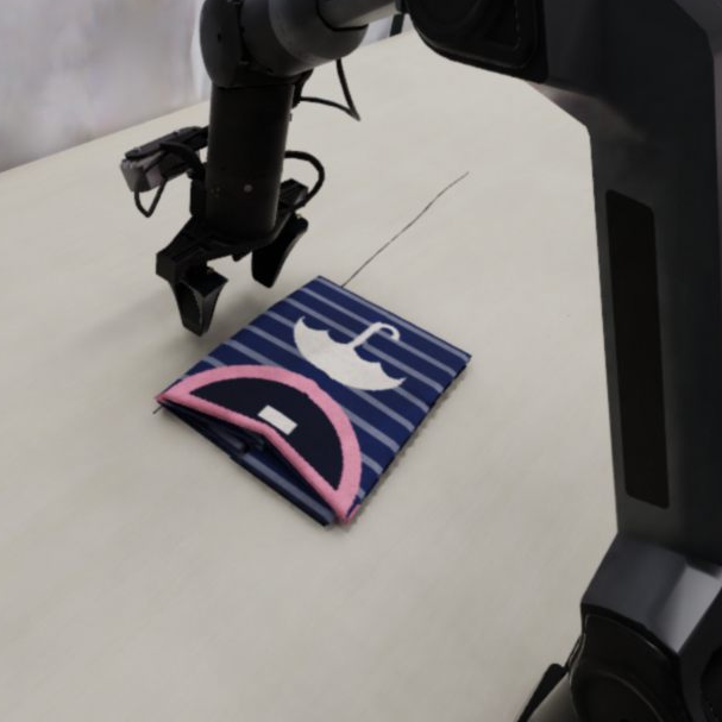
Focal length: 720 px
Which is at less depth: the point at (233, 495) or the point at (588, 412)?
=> That's the point at (233, 495).
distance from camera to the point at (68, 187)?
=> It's about 75.3 cm away.
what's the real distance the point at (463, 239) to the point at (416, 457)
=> Roughly 32.9 cm.
